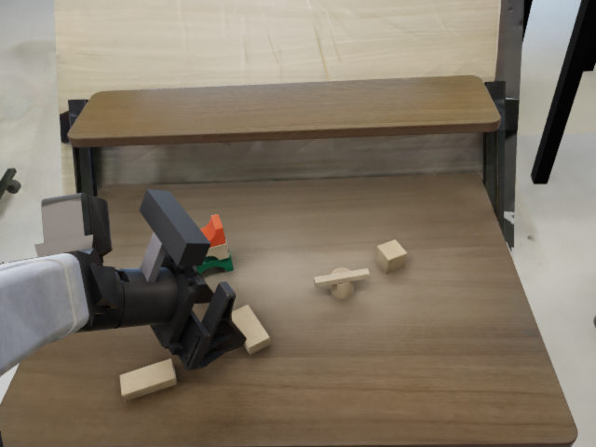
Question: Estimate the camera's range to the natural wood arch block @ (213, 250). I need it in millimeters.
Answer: 703

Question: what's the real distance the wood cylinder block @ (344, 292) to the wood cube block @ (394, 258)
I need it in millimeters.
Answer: 83

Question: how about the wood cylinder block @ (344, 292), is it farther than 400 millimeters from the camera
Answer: Yes

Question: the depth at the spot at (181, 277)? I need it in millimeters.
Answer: 526

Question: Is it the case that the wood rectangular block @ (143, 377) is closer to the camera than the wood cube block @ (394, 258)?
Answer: Yes

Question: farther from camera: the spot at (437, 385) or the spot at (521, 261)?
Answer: spot at (521, 261)

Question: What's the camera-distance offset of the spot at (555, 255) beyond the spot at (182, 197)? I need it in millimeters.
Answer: 811

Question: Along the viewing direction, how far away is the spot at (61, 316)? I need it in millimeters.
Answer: 355

